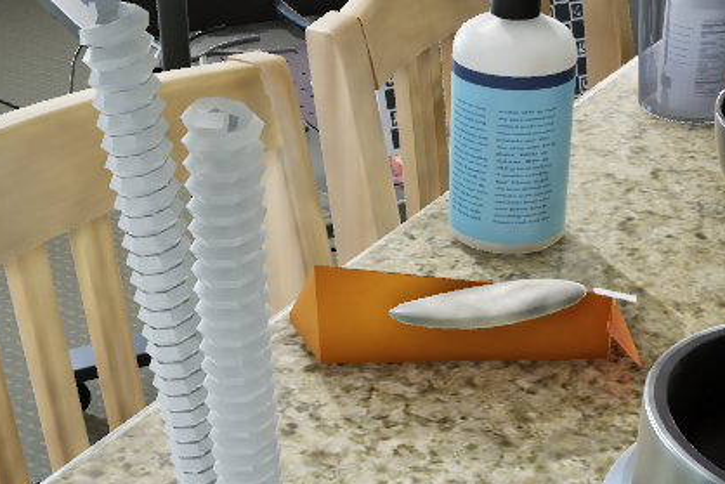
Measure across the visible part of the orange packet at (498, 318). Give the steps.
True size ≈ 16.3 cm
Endpoints: (290, 313), (624, 322)
Size in pixels = sqrt((624 - 290)^2 + (322 - 313)^2) = 334 px
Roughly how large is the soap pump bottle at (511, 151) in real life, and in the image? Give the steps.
True size ≈ 12.7 cm
Endpoints: (508, 252), (515, 20)
Size in pixels = sqrt((515 - 508)^2 + (252 - 20)^2) = 232 px
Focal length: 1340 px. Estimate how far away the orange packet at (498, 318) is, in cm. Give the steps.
Distance = focal length * true size / size in pixels = 1340 * 16.3 / 334 = 65.4 cm
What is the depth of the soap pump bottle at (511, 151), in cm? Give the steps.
Distance = focal length * true size / size in pixels = 1340 * 12.7 / 232 = 73.4 cm
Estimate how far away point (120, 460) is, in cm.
56.9
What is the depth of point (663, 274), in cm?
73.7
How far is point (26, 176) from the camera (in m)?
0.711
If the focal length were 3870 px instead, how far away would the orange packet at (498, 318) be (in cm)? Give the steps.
Distance = focal length * true size / size in pixels = 3870 * 16.3 / 334 = 188.9 cm
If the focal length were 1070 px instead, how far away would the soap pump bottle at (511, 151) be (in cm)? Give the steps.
Distance = focal length * true size / size in pixels = 1070 * 12.7 / 232 = 58.6 cm
